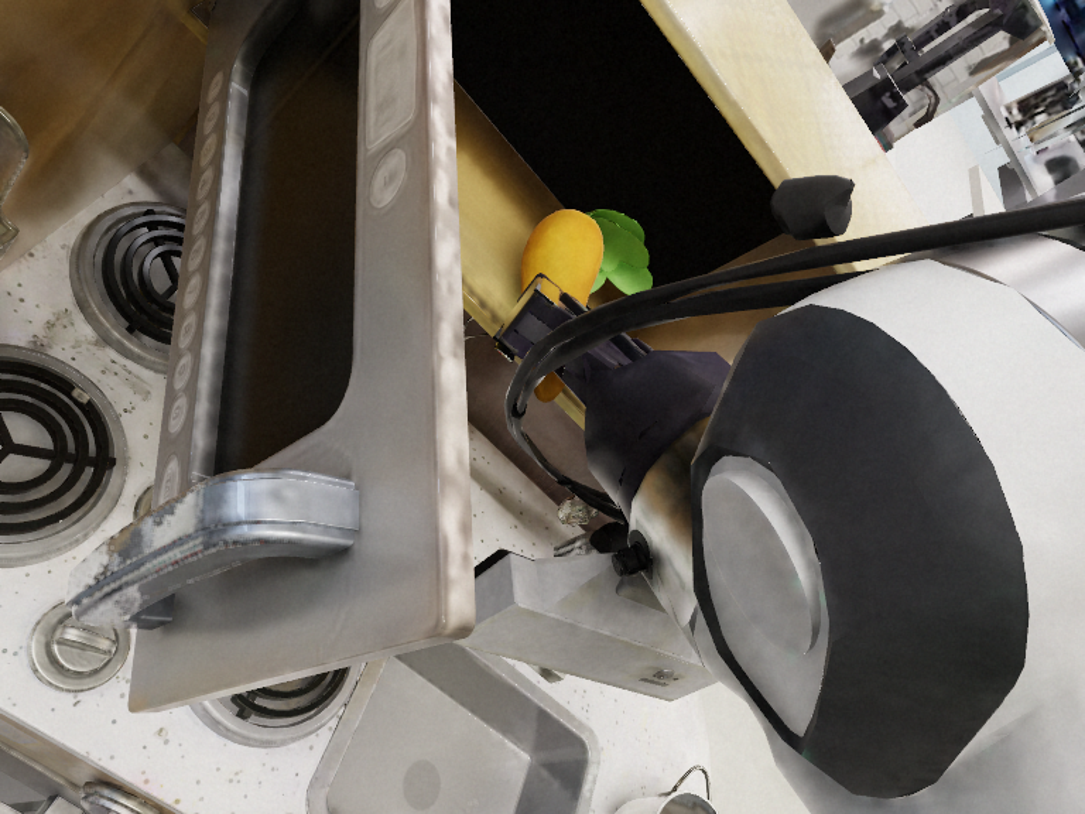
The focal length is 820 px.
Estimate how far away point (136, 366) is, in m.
0.555
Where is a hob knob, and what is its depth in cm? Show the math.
Location: (92, 653)
Edges: (51, 637), (112, 657)
Size in the image = √((112 - 51)² + (657 - 637)²) = 64 px
Actual size ≈ 3.4 cm
Depth = focal length · actual size / size in the image = 820 · 3.4 / 64 = 43.6 cm
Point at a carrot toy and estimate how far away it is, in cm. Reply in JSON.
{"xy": [560, 249], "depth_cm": 43.2}
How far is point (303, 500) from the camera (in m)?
0.176
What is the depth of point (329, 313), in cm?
23.9
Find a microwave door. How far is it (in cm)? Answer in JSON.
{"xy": [369, 372], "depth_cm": 19.8}
